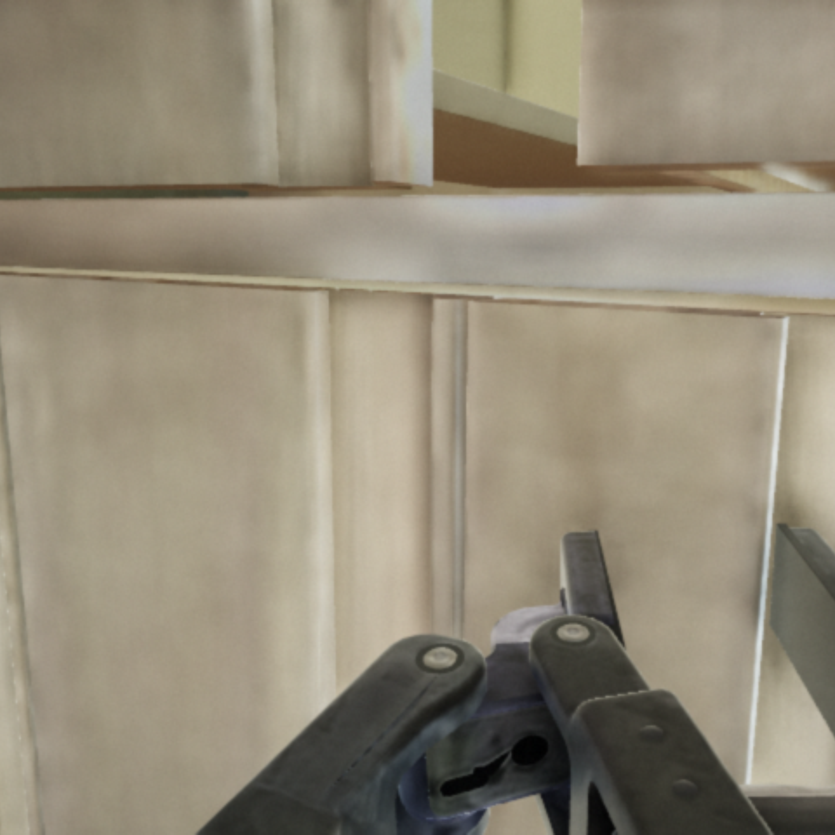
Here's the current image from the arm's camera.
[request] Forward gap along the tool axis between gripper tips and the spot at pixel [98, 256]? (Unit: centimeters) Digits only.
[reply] 8.6
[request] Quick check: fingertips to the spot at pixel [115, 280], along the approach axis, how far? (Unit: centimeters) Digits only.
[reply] 7.4
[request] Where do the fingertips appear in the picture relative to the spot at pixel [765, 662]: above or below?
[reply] above
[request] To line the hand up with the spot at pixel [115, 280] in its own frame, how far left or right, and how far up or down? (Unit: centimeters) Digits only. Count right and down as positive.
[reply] (-13.6, -4.9)
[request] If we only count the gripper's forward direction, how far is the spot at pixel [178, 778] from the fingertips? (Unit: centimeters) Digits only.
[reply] 5.8
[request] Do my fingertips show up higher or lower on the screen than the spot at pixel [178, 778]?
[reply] higher
